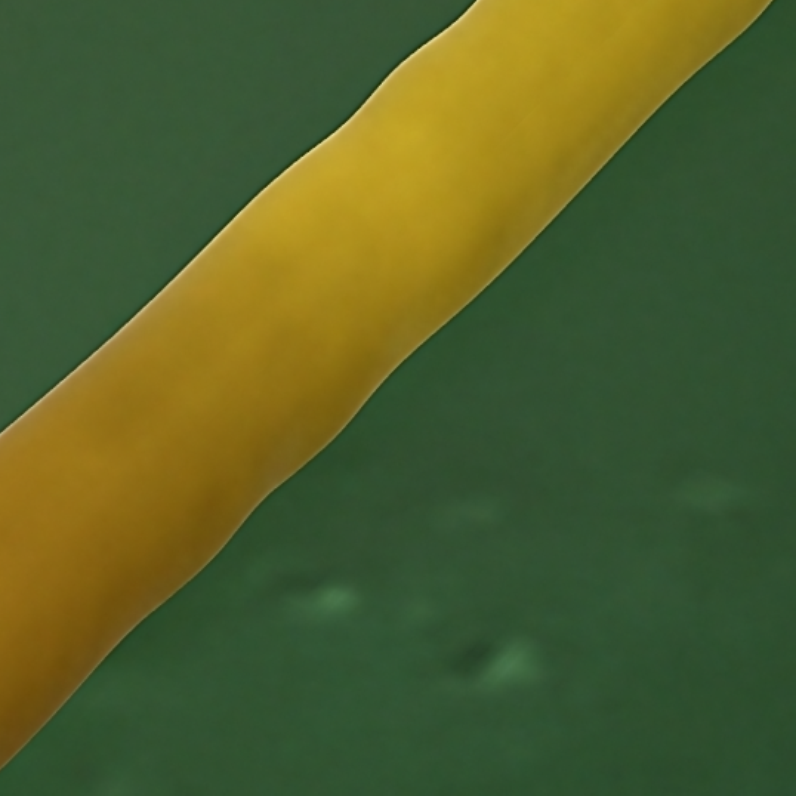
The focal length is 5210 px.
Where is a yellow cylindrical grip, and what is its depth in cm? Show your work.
Location: (332, 323)
Edge pixels: (170, 281), (320, 450)
Size in pixels = sqrt((320 - 170)^2 + (450 - 281)^2) = 226 px
Real size: about 3.5 cm
Depth = focal length * real size / size in pixels = 5210 * 3.5 / 226 = 80.7 cm
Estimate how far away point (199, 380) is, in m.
0.779
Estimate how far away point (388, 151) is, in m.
0.825
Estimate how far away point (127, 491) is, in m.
0.762
